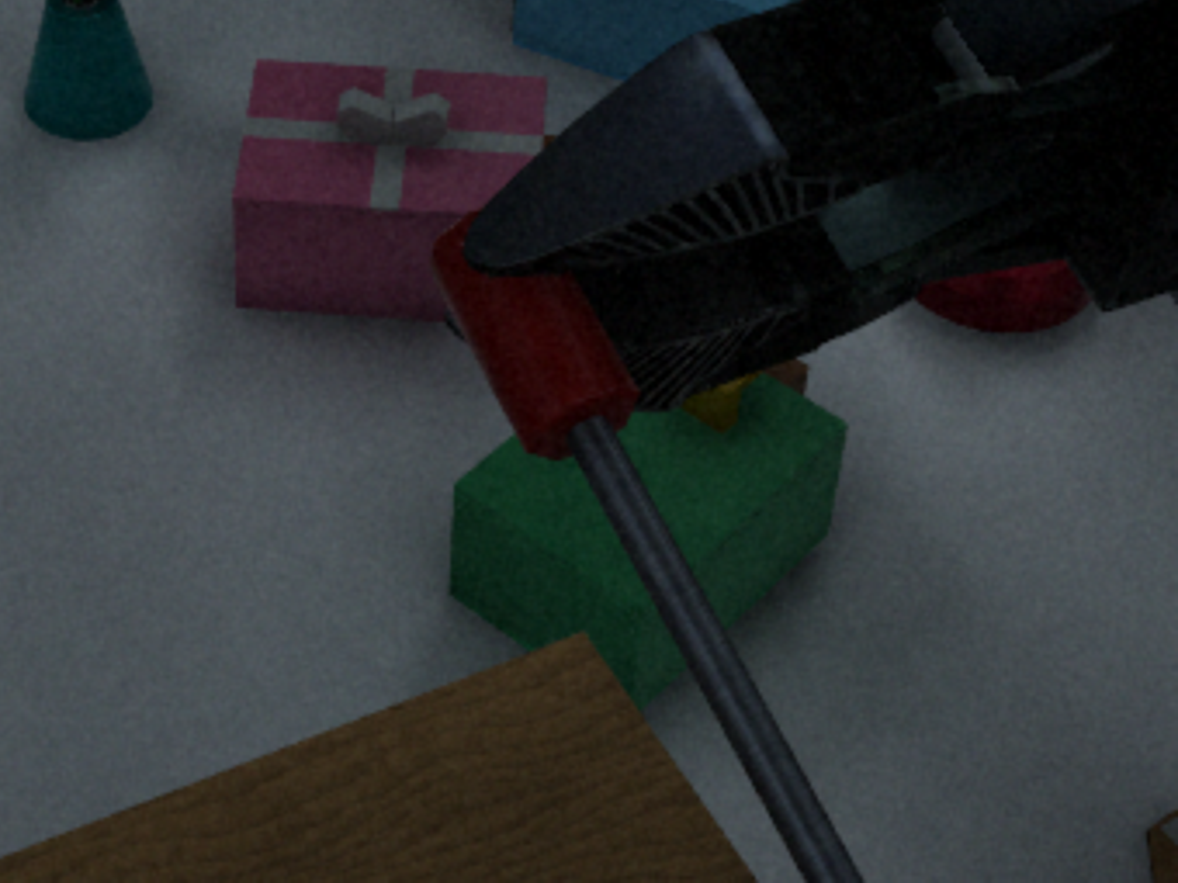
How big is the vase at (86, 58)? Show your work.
True span ≈ 4.1 cm
Endpoints: (32, 58), (142, 58)
Span in the image = 142 − 32 = 110 px
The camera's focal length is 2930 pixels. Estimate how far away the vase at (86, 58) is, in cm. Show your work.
Distance from the camera = focal length × true span ÷ span in the image = 2930 × 4.1 ÷ 110 = 109.2 cm
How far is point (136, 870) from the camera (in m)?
0.557
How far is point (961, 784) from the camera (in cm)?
88.6
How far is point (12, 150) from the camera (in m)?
1.098
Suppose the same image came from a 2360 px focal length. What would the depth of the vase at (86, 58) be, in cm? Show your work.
Distance from the camera = focal length × true span ÷ span in the image = 2360 × 4.1 ÷ 110 = 88.0 cm
